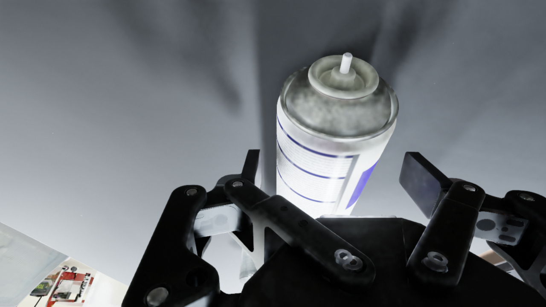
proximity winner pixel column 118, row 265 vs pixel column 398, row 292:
pixel column 398, row 292
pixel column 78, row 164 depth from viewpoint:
0.23 metres
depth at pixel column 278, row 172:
0.16 metres
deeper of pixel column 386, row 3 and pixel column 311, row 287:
pixel column 386, row 3
